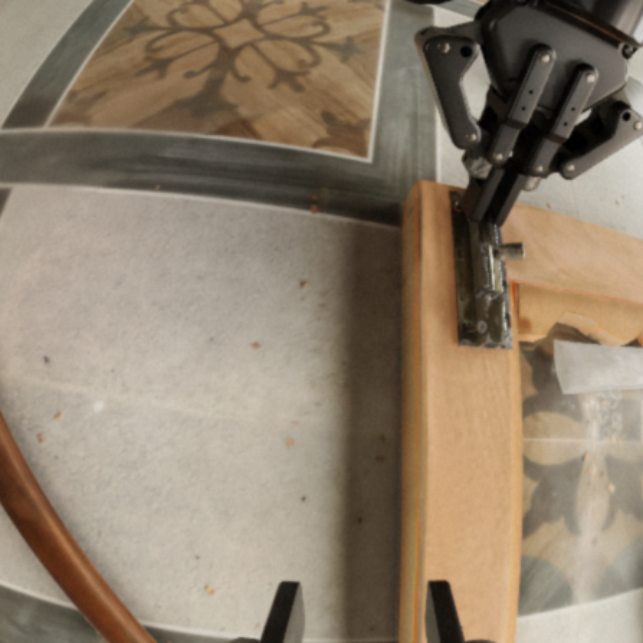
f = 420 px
Q1. How far is the whitish plastic scrap at column 630, row 367 from where the picture was taken? No need to be exact.
A1. 25 cm.

Q2. What's the camera depth reading for point column 5, row 613? No need to be exact.
A2. 16 cm.

Q3. So how much further back is point column 194, row 92 than the metal tower bolt at column 484, row 246, then? No need to be exact.
A3. 6 cm.

Q4. Distance from the whitish plastic scrap at column 630, row 367 to the metal tower bolt at column 484, row 246? No need to be exact.
A4. 15 cm.

Q5. Find the distance between point column 32, row 272 and the camera. No need to be exact.
A5. 22 cm.

